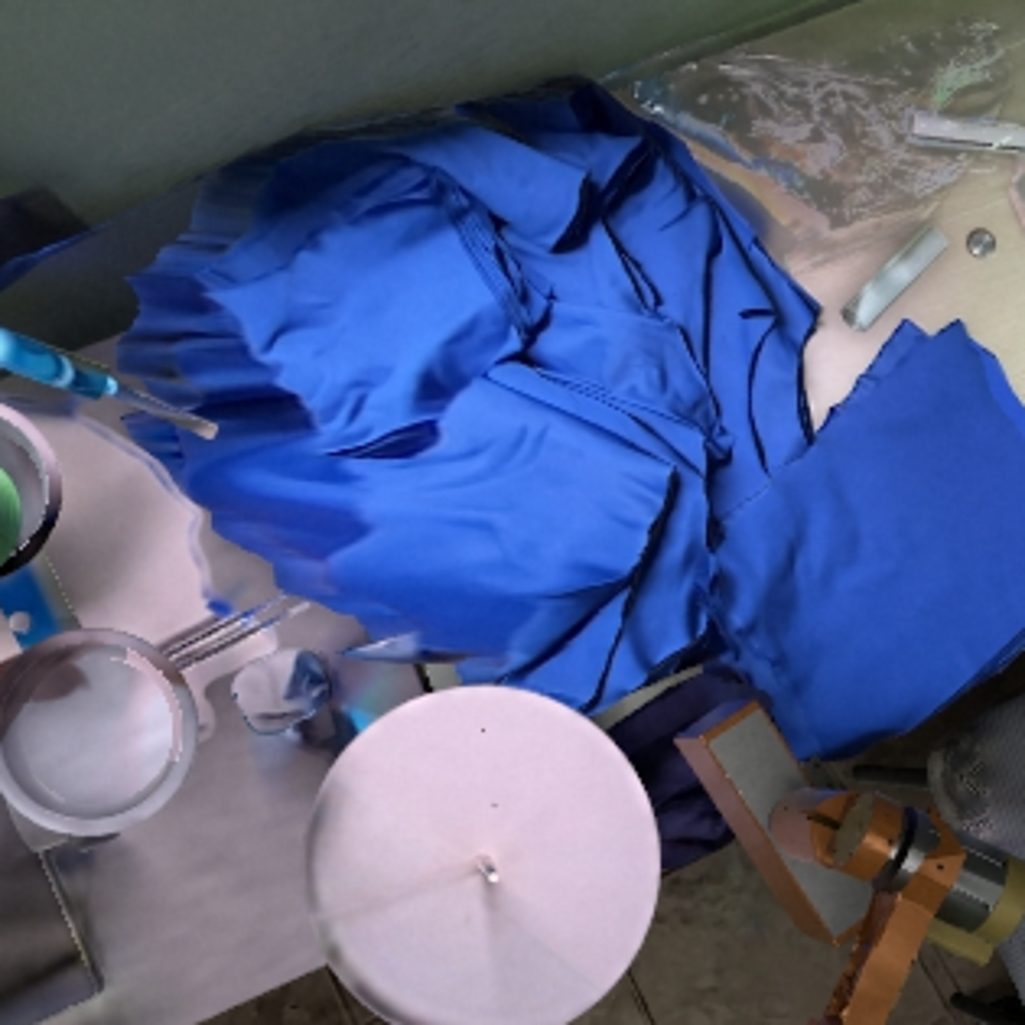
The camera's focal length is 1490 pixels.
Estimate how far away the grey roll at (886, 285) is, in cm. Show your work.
Actual size ≈ 10.5 cm
Edge pixels: (847, 325), (941, 231)
Size in the image = sqrt((941 - 847)^2 + (325 - 231)^2) = 133 px
Distance from the camera = focal length * actual size / size in the image = 1490 * 10.5 / 133 = 117.6 cm
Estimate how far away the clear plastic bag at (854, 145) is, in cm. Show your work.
Actual size ≈ 15.6 cm
Edge pixels: (834, 61), (879, 243)
Size in the image = sqrt((879 - 834)^2 + (243 - 61)^2) = 187 px
Distance from the camera = focal length * actual size / size in the image = 1490 * 15.6 / 187 = 124.3 cm
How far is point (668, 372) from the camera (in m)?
1.16
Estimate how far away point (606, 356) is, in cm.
114.1
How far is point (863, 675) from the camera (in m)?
1.18
